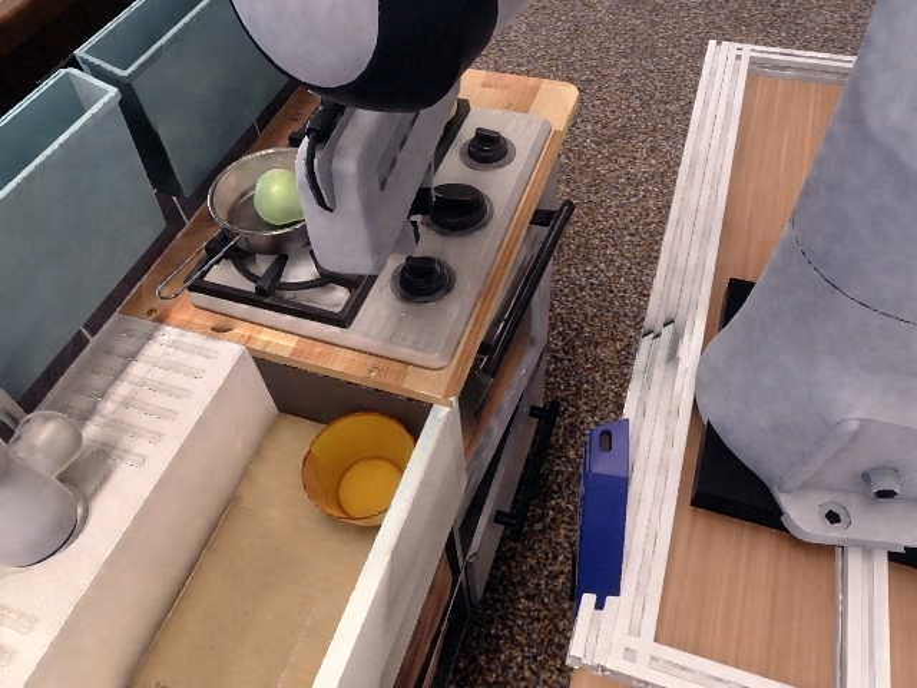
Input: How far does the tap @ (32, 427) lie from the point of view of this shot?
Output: 40.9 cm
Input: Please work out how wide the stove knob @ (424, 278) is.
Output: 3.4 cm
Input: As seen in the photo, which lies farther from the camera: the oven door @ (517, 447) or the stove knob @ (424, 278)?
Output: the oven door
